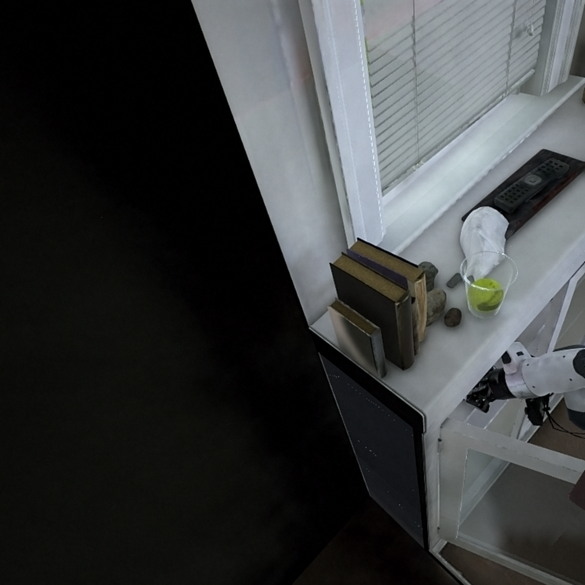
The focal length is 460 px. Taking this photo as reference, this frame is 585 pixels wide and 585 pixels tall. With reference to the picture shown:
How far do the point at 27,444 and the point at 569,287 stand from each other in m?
1.149

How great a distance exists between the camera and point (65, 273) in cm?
55.9

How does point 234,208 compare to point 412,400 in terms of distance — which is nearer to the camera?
point 234,208

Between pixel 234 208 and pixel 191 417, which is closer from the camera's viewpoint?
pixel 234 208

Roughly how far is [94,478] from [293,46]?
73.8 cm

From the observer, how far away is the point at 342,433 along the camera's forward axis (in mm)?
1365

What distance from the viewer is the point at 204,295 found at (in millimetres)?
729

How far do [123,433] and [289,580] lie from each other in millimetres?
1276

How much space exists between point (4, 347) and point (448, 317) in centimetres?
72.7

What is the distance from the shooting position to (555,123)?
47.37 inches

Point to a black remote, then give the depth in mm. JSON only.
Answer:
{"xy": [513, 192], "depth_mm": 1041}

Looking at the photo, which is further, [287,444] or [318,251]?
[287,444]

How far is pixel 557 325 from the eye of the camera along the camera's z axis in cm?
120.5

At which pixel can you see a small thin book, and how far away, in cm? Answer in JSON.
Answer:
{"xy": [370, 349], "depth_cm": 78.2}

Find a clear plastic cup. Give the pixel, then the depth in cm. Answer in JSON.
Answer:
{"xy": [486, 307], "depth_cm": 85.0}

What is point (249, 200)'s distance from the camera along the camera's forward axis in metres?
0.697

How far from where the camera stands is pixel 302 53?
2.078ft

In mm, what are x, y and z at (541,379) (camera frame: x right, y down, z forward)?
(533, 186, 977)

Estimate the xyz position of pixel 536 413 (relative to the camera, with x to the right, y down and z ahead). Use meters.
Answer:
(0.563, 0.280, 1.054)

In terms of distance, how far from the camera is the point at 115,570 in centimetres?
92.6
